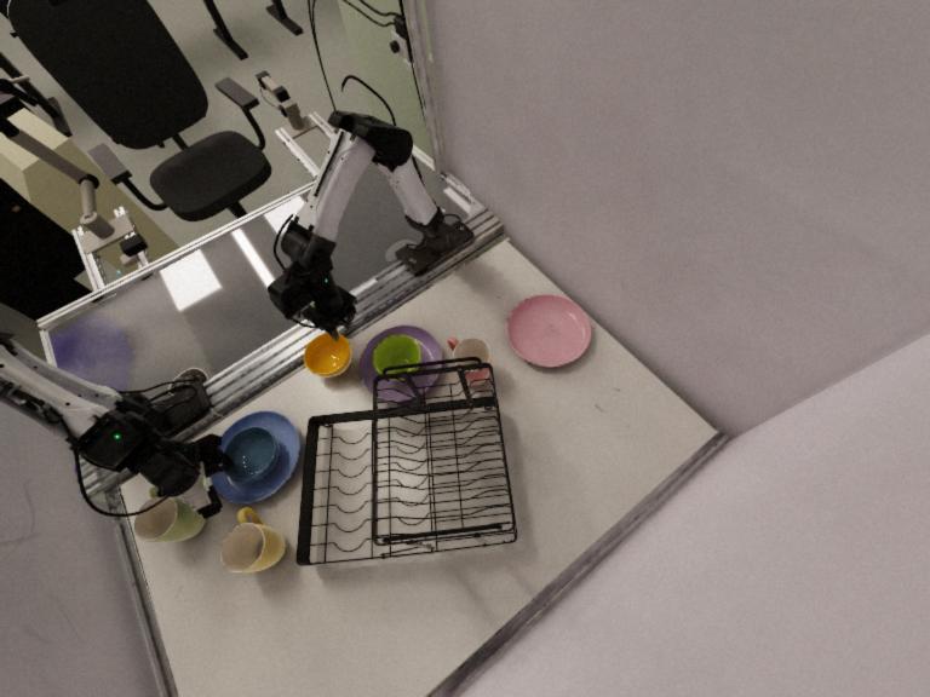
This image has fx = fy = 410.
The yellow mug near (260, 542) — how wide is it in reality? 4.3 inches
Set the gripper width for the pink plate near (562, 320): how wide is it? 7.9 inches
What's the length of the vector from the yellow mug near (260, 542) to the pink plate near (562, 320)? 32.3 inches
